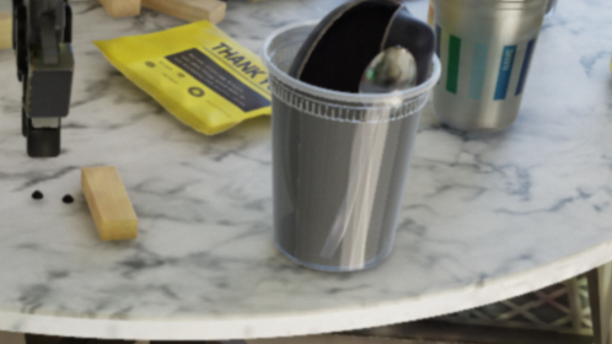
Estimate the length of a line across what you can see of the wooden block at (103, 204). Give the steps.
Physical size ≈ 2.7 cm
Edge pixels: (89, 210), (127, 195)
Size in pixels = sqrt((127 - 89)^2 + (210 - 195)^2) = 41 px
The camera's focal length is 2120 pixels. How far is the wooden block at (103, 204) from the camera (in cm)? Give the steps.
Distance = focal length * physical size / size in pixels = 2120 * 2.7 / 41 = 139.6 cm
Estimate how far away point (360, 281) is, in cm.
137.6
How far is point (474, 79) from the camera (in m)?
1.531
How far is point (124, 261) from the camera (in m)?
1.375
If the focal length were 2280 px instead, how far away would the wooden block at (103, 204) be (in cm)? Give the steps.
Distance = focal length * physical size / size in pixels = 2280 * 2.7 / 41 = 150.1 cm
